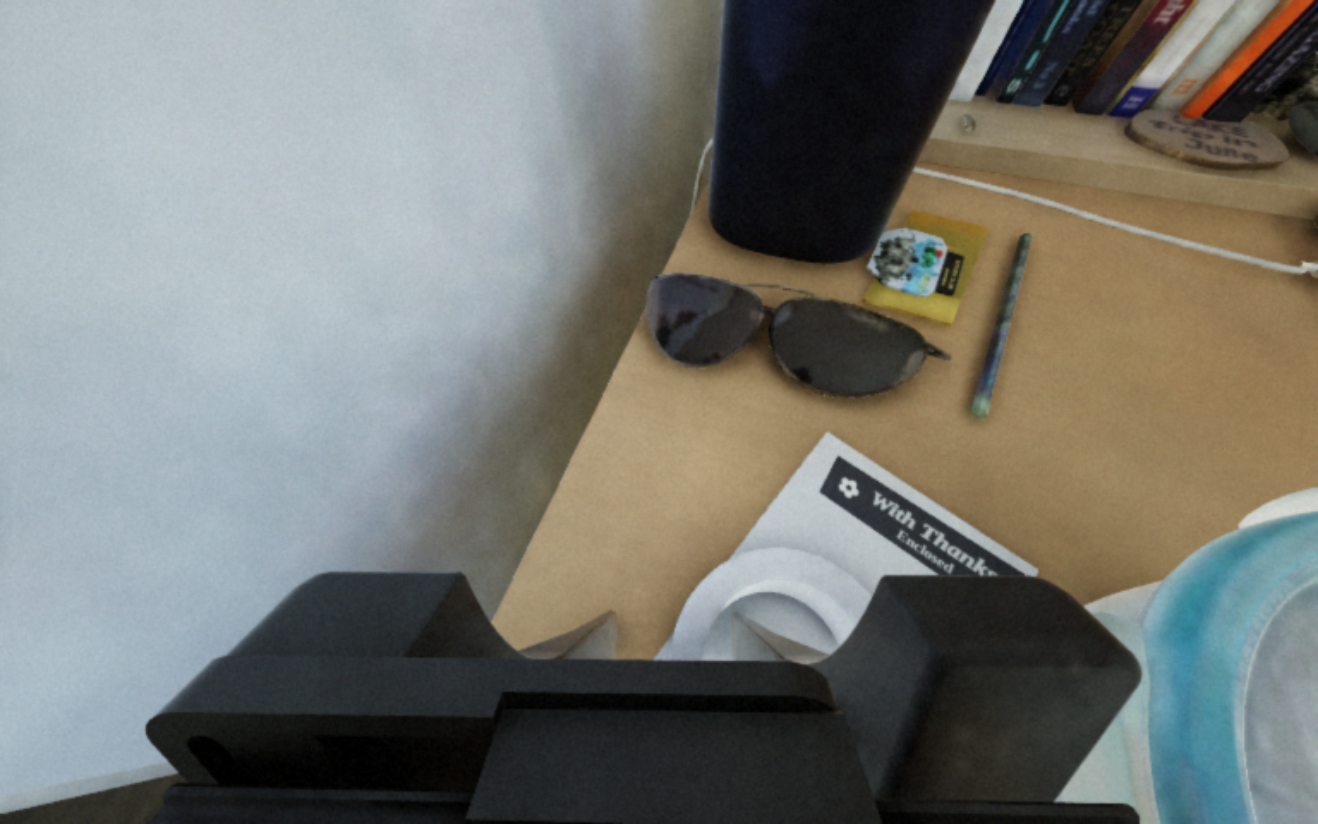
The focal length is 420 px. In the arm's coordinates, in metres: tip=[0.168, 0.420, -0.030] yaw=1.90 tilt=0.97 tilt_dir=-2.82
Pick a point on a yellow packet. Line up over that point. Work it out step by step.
Yellow packet: at (936, 304)
Spot straight below the gripper: (673, 625)
Offset right in the picture ≈ 0.154 m
Offset up in the picture ≈ 0.167 m
Picture right, in the arm's axes = (cos(yaw), sin(yaw)) = (cos(1.90), sin(1.90)) = (-0.323, 0.946)
Picture up, in the arm's axes = (-sin(yaw), cos(yaw)) = (-0.946, -0.323)
Move = offset right · picture right + offset up · picture up = 0.154 · (-0.323, 0.946) + 0.167 · (-0.946, -0.323) = (-0.208, 0.092) m
Target = tip + move = (0.168, 0.420) + (-0.208, 0.092) = (-0.040, 0.512) m
Distance to move = √((-0.208)² + 0.092²) = 0.227 m
Already lined up (within 0.02 m)? 0.227 ≥ 0.02, so no
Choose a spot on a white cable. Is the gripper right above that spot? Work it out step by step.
White cable: at (1088, 215)
Spot straight below the gripper: (673, 625)
Offset right in the picture ≈ 0.280 m
Offset up in the picture ≈ 0.246 m
Picture right, in the arm's axes = (cos(yaw), sin(yaw)) = (cos(1.90), sin(1.90)) = (-0.323, 0.946)
Picture up, in the arm's axes = (-sin(yaw), cos(yaw)) = (-0.946, -0.323)
Move = offset right · picture right + offset up · picture up = 0.280 · (-0.323, 0.946) + 0.246 · (-0.946, -0.323) = (-0.323, 0.185) m
Target = tip + move = (0.168, 0.420) + (-0.323, 0.185) = (-0.155, 0.605) m
Distance to move = √((-0.323)² + 0.185²) = 0.372 m
Lined up (within 0.02 m)? 0.372 ≥ 0.02, so no
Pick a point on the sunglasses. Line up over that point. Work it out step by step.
Sunglasses: at (699, 332)
Spot straight below the gripper: (673, 625)
Offset right in the picture ≈ 0.015 m
Offset up in the picture ≈ 0.140 m
Picture right, in the arm's axes = (cos(yaw), sin(yaw)) = (cos(1.90), sin(1.90)) = (-0.323, 0.946)
Picture up, in the arm's axes = (-sin(yaw), cos(yaw)) = (-0.946, -0.323)
Move = offset right · picture right + offset up · picture up = 0.015 · (-0.323, 0.946) + 0.140 · (-0.946, -0.323) = (-0.137, -0.031) m
Target = tip + move = (0.168, 0.420) + (-0.137, -0.031) = (0.031, 0.389) m
Distance to move = √((-0.137)² + (-0.031)²) = 0.140 m
Already lined up (within 0.02 m)? 0.140 ≥ 0.02, so no
